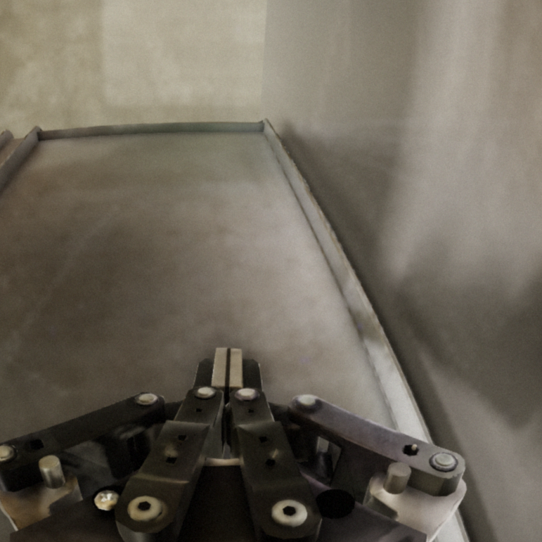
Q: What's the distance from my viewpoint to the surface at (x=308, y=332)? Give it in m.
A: 0.189
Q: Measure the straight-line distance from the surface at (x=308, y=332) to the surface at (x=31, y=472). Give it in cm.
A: 14.6
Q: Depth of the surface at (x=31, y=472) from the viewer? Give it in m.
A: 0.066
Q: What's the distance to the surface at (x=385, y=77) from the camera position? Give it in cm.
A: 16.9
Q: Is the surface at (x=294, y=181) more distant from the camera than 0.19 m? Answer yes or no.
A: yes
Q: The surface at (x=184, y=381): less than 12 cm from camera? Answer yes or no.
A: no
